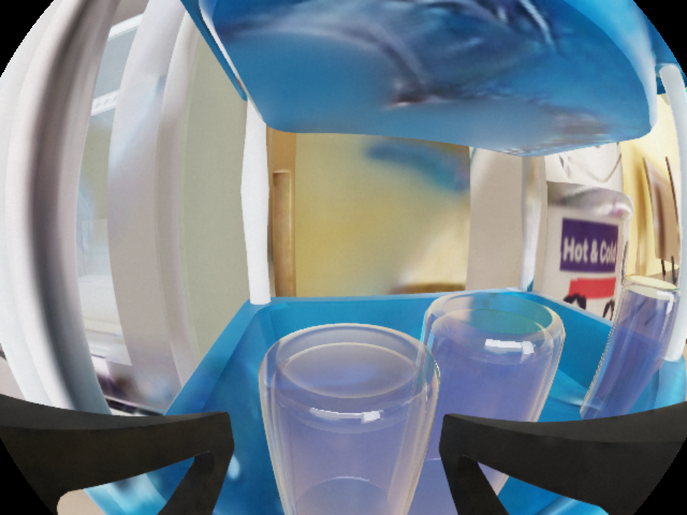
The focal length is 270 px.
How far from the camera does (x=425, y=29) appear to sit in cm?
8.6

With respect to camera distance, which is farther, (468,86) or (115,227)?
(115,227)

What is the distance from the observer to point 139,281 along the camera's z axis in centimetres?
18.2

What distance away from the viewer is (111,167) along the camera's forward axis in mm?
163

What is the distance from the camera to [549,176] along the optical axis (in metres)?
0.362

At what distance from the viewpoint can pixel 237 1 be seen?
0.065 metres

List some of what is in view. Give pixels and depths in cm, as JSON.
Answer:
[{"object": "clear glass", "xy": [340, 407], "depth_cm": 5.9}]

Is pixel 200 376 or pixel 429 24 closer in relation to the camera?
pixel 429 24

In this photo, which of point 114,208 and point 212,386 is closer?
point 212,386

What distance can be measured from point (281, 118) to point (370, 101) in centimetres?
8.4

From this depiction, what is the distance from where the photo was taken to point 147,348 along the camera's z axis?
0.628ft

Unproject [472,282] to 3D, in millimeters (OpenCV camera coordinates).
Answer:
(290, 57, 549)

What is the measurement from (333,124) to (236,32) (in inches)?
6.20

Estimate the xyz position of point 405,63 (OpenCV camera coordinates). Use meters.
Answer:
(0.035, -0.109, 0.121)

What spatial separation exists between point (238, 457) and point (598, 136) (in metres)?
0.387

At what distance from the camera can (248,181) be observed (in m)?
0.271

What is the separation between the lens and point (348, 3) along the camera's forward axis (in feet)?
0.240

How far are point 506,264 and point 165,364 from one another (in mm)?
532
